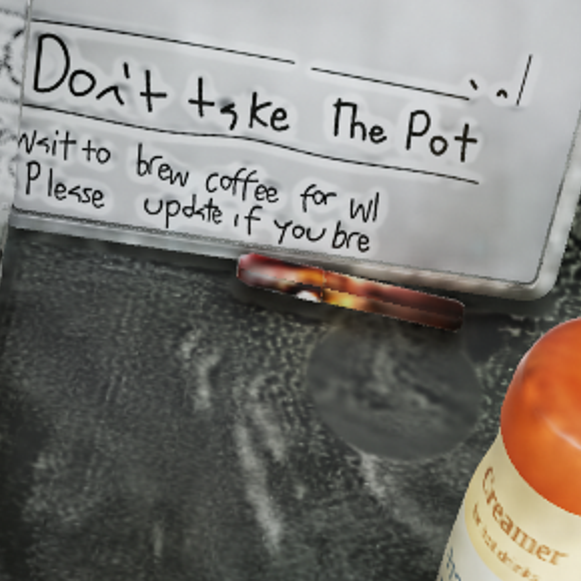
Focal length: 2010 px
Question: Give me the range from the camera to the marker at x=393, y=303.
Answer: ~0.956 m

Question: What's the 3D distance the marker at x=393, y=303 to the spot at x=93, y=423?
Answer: ~0.156 m

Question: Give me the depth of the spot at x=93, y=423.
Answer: ~0.905 m

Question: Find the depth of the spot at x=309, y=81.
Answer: ~0.917 m

